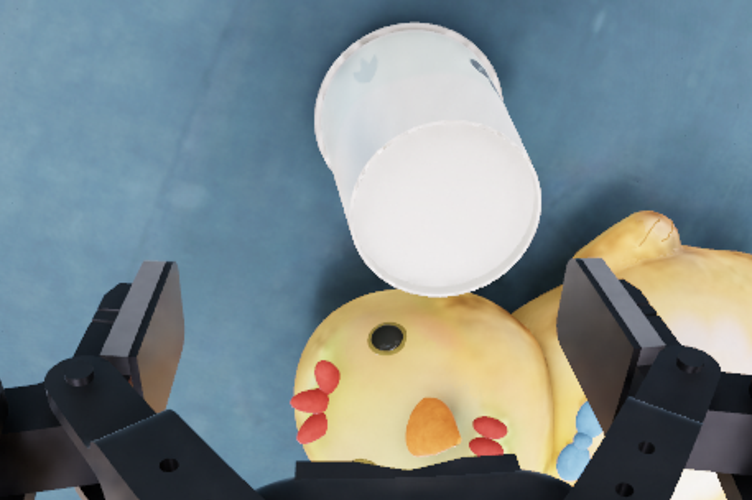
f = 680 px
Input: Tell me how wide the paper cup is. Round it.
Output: 0.05 m.
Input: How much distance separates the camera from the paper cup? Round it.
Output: 0.18 m.
